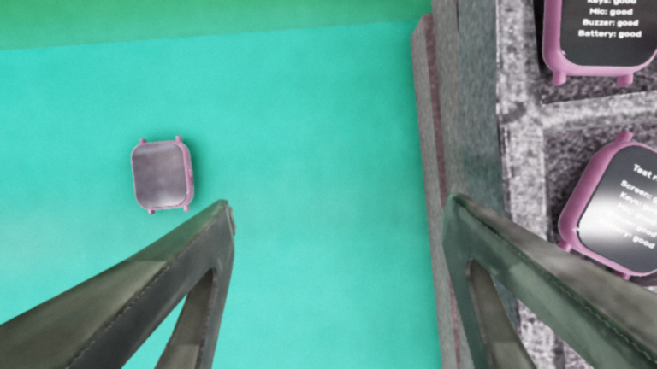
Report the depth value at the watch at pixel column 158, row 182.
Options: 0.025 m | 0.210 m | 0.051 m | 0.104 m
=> 0.210 m
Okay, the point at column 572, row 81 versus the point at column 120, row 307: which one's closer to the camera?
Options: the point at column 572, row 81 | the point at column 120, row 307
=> the point at column 120, row 307
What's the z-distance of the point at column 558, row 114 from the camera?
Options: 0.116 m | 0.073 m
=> 0.116 m
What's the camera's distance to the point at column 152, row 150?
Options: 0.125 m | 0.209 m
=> 0.209 m
